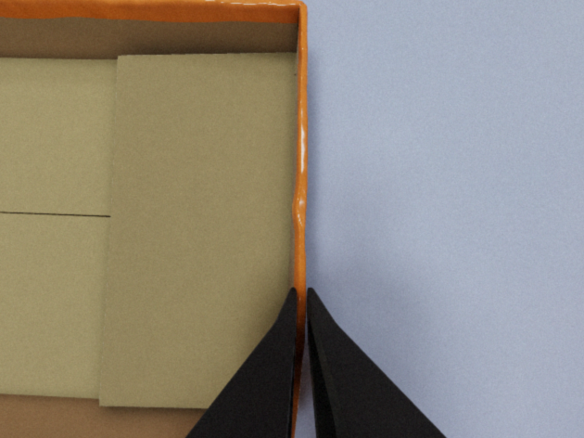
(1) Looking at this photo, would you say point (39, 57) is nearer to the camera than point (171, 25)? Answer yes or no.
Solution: No.
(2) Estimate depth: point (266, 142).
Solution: 123 mm.
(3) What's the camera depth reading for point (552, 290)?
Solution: 122 mm.
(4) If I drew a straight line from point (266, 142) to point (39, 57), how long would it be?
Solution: 194 mm.
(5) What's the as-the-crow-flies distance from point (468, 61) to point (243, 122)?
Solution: 177 mm.
